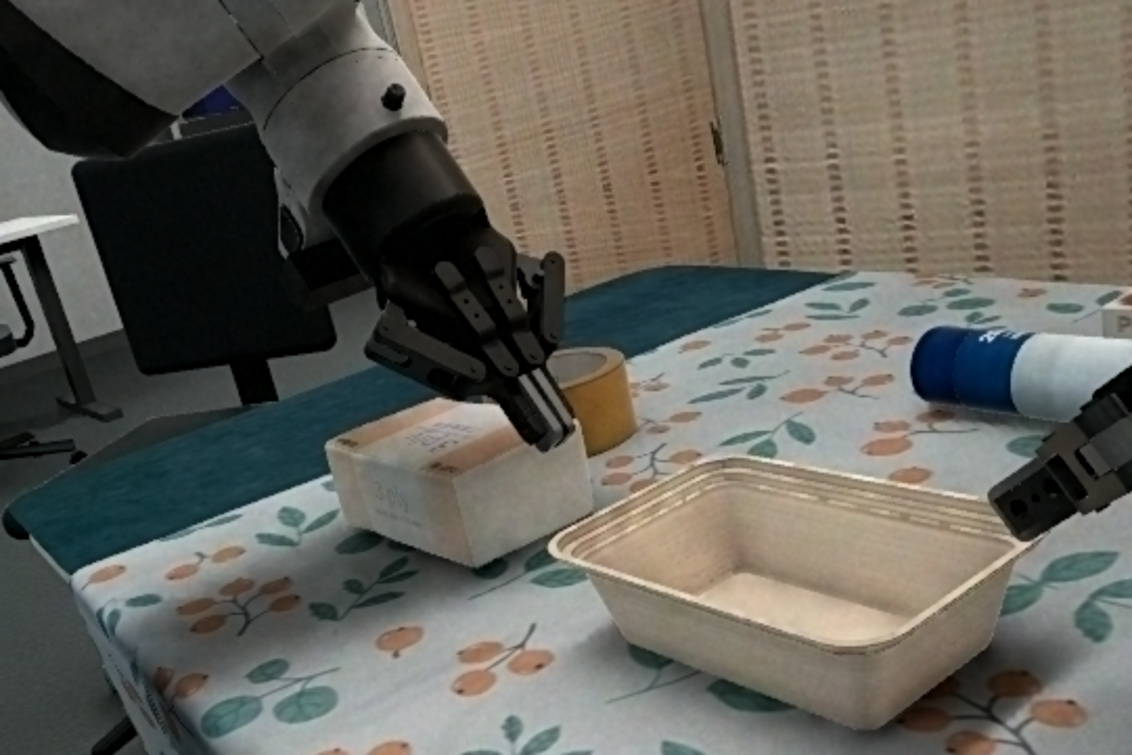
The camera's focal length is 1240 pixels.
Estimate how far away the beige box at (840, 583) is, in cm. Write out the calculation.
Actual size: about 17.7 cm
Edges: (621, 500), (989, 639)
Size in the image = sqrt((989 - 621)^2 + (639 - 500)^2) = 393 px
Depth = focal length * actual size / size in the image = 1240 * 17.7 / 393 = 55.8 cm
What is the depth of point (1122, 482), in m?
0.324
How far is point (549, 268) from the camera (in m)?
0.665
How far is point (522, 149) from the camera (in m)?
1.741
